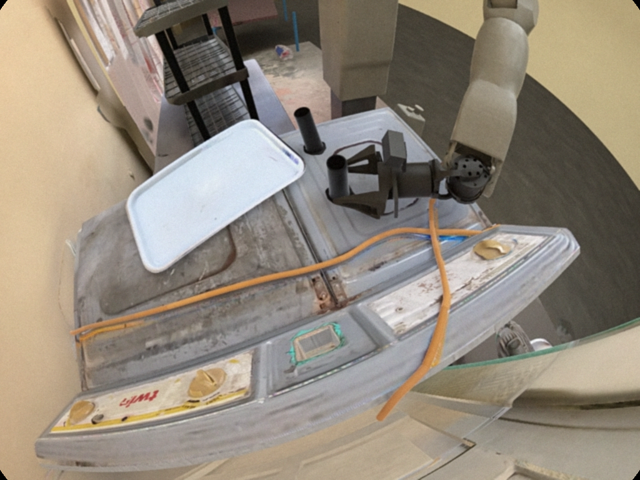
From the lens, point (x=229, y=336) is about 375 mm away.
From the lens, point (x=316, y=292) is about 402 mm away.
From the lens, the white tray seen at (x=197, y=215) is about 462 mm away.
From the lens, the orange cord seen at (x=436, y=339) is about 213 mm away.
